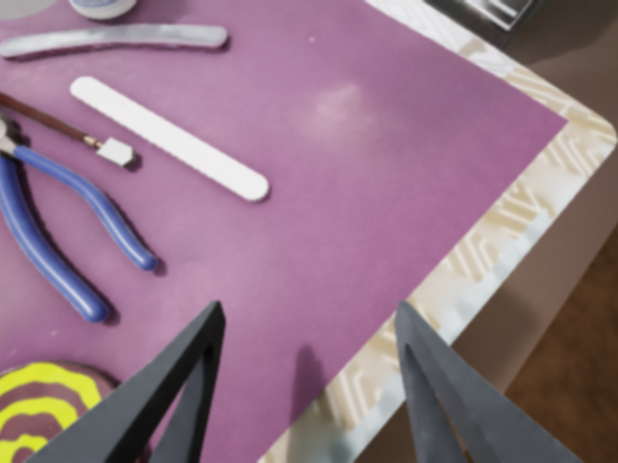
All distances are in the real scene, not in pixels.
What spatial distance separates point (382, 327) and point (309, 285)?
0.052m

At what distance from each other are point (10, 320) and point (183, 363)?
0.172m

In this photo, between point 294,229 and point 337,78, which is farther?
point 337,78

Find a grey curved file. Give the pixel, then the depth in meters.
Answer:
(126, 32), 0.241 meters

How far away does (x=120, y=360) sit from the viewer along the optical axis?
16.9cm

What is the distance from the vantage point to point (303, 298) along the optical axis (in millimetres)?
179

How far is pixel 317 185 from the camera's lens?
203 millimetres

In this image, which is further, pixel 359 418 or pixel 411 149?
pixel 411 149

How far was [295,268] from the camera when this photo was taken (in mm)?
185

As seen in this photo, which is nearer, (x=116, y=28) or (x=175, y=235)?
(x=175, y=235)

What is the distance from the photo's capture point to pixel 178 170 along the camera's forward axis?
0.207m

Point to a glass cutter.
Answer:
(122, 155)

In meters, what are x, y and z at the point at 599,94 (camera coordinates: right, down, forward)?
(1.207, -0.567, 1.162)

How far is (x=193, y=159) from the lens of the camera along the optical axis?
0.204m

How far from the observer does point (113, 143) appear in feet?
0.671

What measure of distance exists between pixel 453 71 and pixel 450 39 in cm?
3.8

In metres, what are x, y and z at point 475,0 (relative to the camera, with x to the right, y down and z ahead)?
(0.597, -0.827, 1.014)

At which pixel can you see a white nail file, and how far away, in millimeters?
(207,164), 203 millimeters

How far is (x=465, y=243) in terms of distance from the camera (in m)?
0.192
